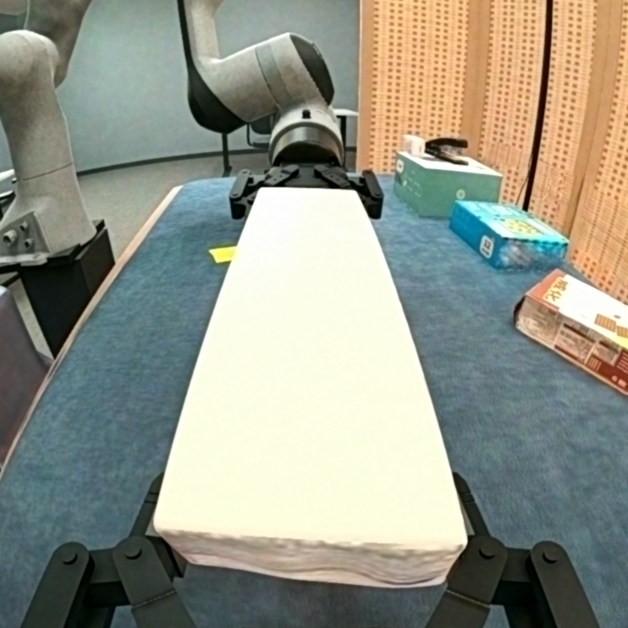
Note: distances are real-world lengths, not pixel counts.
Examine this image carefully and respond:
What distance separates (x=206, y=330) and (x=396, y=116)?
33.30 inches

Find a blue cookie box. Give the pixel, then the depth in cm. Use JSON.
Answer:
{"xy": [476, 227], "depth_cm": 55.5}

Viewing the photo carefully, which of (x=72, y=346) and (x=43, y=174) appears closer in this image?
(x=72, y=346)

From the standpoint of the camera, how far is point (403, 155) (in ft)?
2.43

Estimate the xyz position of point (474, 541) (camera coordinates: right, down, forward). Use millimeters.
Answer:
(44, 61, 86)

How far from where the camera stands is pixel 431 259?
21.16 inches

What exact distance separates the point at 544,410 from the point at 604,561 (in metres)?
0.15

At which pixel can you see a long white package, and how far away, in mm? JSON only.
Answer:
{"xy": [310, 338], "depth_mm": 143}

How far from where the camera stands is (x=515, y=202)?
912 millimetres

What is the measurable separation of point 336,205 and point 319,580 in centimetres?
24.5

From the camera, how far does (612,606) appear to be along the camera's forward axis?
14.1cm

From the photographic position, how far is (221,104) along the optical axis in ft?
1.36

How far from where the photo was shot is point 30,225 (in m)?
0.51

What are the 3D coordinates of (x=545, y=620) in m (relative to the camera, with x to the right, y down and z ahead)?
(0.058, 0.074, 0.061)

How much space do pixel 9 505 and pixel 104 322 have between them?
0.24 metres

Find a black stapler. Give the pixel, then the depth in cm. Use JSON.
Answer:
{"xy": [435, 151], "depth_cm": 76.0}

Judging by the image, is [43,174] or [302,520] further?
[43,174]

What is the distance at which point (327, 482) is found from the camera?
0.302 feet

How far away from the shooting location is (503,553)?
8.0 centimetres

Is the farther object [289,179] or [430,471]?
[289,179]
